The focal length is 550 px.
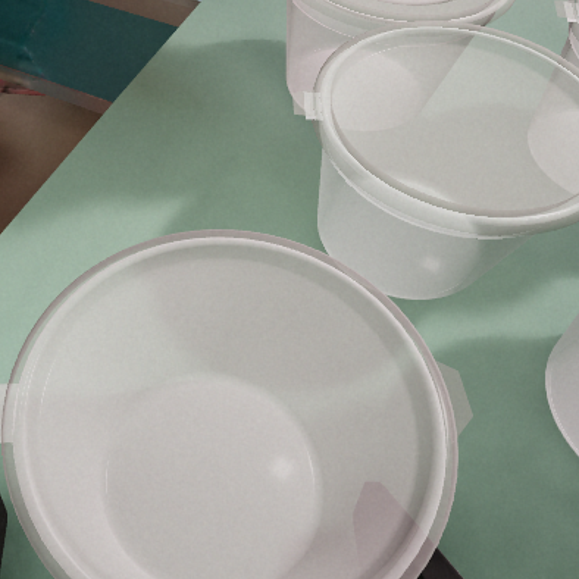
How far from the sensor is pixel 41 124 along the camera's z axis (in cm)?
97.8

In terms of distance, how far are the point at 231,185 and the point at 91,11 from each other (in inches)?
29.76

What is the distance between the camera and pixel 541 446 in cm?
14.6

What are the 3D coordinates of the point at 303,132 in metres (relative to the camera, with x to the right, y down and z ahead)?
(0.002, -0.054, 0.199)

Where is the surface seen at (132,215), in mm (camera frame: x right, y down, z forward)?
(-49, -23, 165)

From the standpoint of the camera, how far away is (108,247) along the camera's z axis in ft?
0.514

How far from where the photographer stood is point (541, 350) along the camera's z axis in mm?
163

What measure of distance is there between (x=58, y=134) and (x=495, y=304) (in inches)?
38.64

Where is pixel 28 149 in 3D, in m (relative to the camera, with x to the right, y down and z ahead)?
(-0.475, -0.255, 0.937)

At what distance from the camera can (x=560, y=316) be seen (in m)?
0.171

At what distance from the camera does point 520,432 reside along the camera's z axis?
14.7 cm

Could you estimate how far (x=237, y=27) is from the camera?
229mm

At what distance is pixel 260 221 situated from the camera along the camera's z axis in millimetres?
173

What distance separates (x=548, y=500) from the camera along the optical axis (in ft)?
0.454
